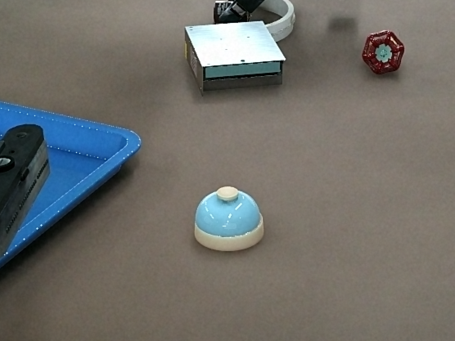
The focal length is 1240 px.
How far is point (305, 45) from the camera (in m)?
1.600
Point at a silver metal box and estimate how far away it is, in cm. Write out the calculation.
Location: (250, 63)
Endpoints: (188, 62), (279, 49)
Size in pixels = √((279 - 188)² + (62 - 49)²) = 92 px
True size ≈ 11.8 cm
Depth = focal length · true size / size in pixels = 1240 · 11.8 / 92 = 159.0 cm
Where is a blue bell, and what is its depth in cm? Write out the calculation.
Location: (225, 219)
Endpoints: (195, 218), (262, 218)
Size in pixels = 262 - 195 = 67 px
True size ≈ 6.3 cm
Depth = focal length · true size / size in pixels = 1240 · 6.3 / 67 = 116.6 cm
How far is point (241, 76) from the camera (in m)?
1.477
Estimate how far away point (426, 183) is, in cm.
125.9
